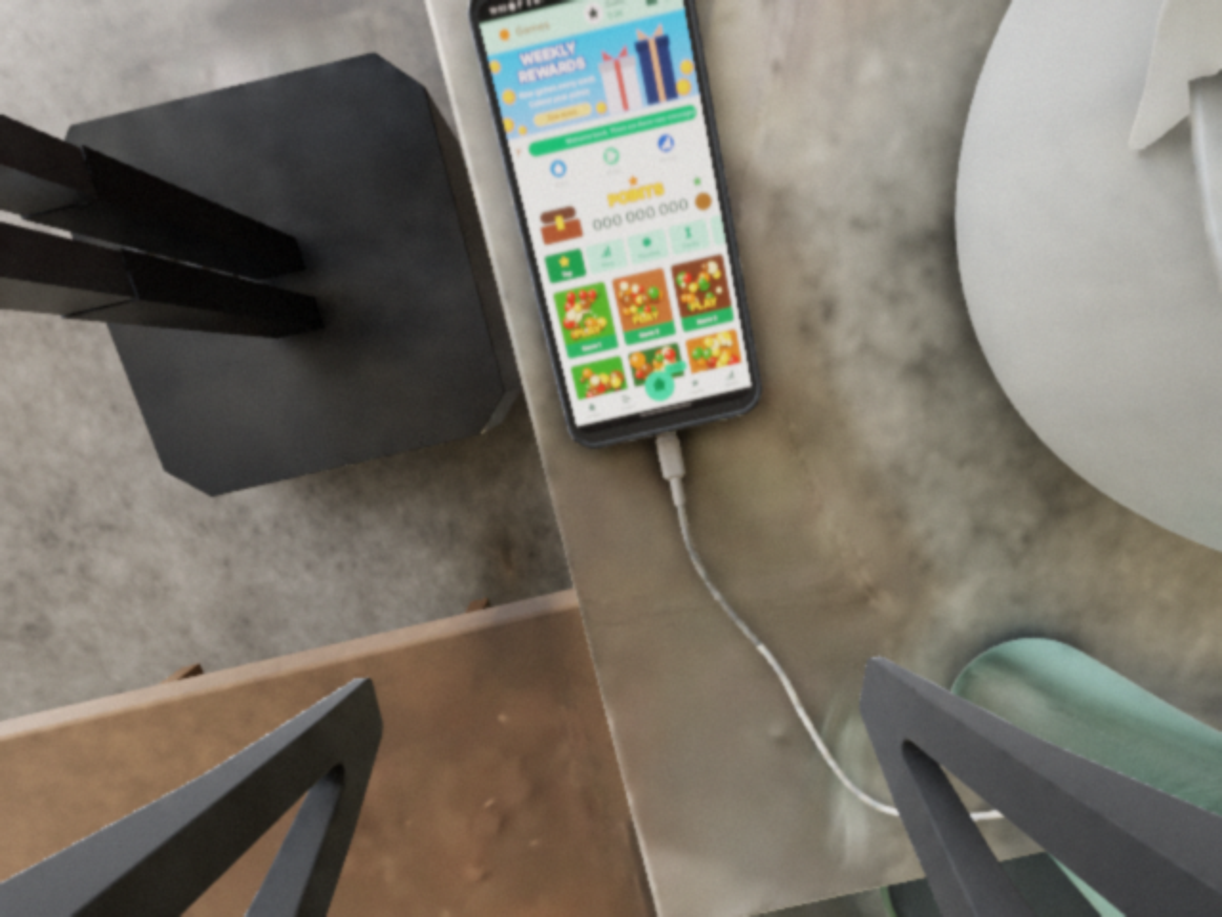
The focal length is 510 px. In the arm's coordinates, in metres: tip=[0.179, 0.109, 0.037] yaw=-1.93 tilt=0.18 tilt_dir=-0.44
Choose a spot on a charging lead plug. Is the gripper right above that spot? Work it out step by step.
Charging lead plug: pixel (669, 440)
Going straight down, the gripper lands at: (608, 520)
Error right in the picture ≈ 0.026 m
Error up in the picture ≈ 0.035 m
Picture right, in the arm's axes = (cos(yaw), sin(yaw)) = (cos(-1.93), sin(-1.93)) = (-0.352, -0.936)
Picture up, in the arm's axes = (-sin(yaw), cos(yaw)) = (0.936, -0.352)
Move = error right × picture right + error up × picture up = 0.026 × (-0.352, -0.936) + 0.035 × (0.936, -0.352) = (0.024, -0.037) m
Target = tip + move = (0.179, 0.109) + (0.024, -0.037) = (0.203, 0.072) m
Distance to move = √(0.024² + (-0.037)²) = 0.044 m
Lined up (within 0.02 m)? 0.044 ≥ 0.02, so no
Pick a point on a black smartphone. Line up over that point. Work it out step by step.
Black smartphone: pixel (602, 136)
Going straight down, the gripper lands at: (608, 520)
Error right in the picture ≈ 0.003 m
Error up in the picture ≈ 0.149 m
Picture right, in the arm's axes = (cos(yaw), sin(yaw)) = (cos(-1.93), sin(-1.93)) = (-0.352, -0.936)
Picture up, in the arm's axes = (-sin(yaw), cos(yaw)) = (0.936, -0.352)
Move = error right × picture right + error up × picture up = 0.003 × (-0.352, -0.936) + 0.149 × (0.936, -0.352) = (0.138, -0.055) m
Target = tip + move = (0.179, 0.109) + (0.138, -0.055) = (0.317, 0.054) m
Distance to move = √(0.138² + (-0.055)²) = 0.149 m
Lined up already (within 0.02 m)? 0.149 ≥ 0.02, so no
